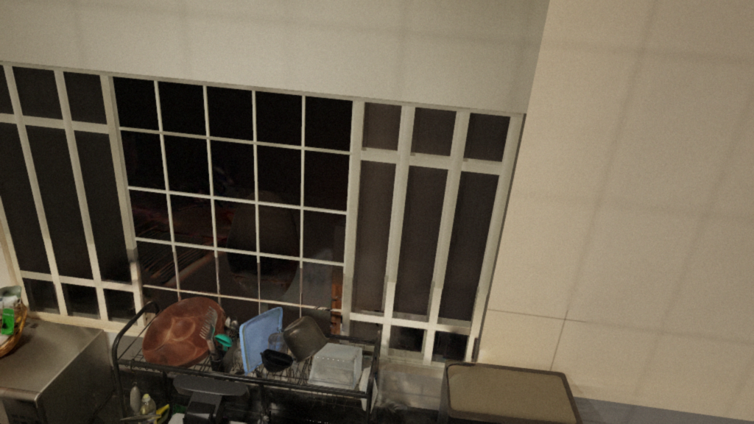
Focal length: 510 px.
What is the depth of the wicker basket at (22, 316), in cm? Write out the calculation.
Actual size ≈ 18.6 cm
Edge pixels: (4, 354), (26, 307)
Size in pixels = √((26 − 4)² + (354 − 307)²) = 52 px
Depth = focal length × actual size / size in pixels = 510 × 18.6 / 52 = 182.4 cm
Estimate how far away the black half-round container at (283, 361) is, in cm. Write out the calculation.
Actual size ≈ 10.1 cm
Edge pixels: (262, 360), (292, 360)
Size in pixels = 292 − 262 = 30 px
Depth = focal length × actual size / size in pixels = 510 × 10.1 / 30 = 171.7 cm
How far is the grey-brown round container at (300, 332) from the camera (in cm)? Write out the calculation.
Actual size ≈ 11.9 cm
Edge pixels: (288, 348), (319, 327)
Size in pixels = √((319 − 288)² + (348 − 327)²) = 37 px
Depth = focal length × actual size / size in pixels = 510 × 11.9 / 37 = 164.0 cm
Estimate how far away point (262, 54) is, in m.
1.507
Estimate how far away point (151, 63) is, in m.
1.557
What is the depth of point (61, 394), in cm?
176.5
